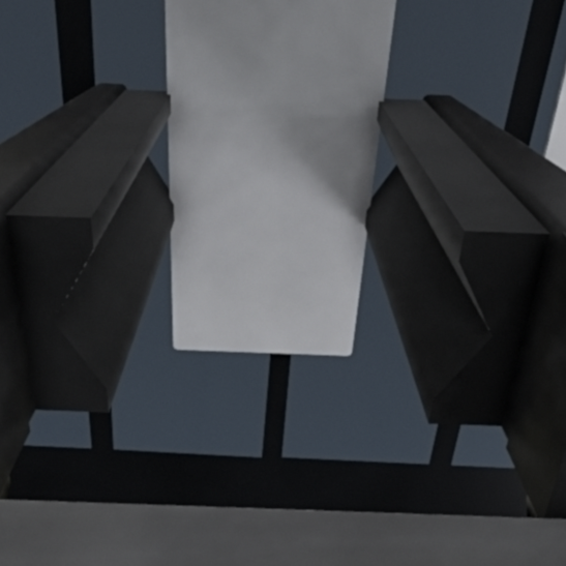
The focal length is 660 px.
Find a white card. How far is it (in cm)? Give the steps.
Location: (306, 96)
Endpoints: (168, 126), (378, 135)
Apparent span = sqrt((378 - 168)**2 + (135 - 126)**2) = 210 px
Physical span ~ 3.4 cm
Distance from the camera = focal length * physical span / apparent span = 660 * 3.4 / 210 = 10.7 cm
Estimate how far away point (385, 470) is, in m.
0.182
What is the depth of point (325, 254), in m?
0.116
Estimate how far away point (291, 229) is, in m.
0.113
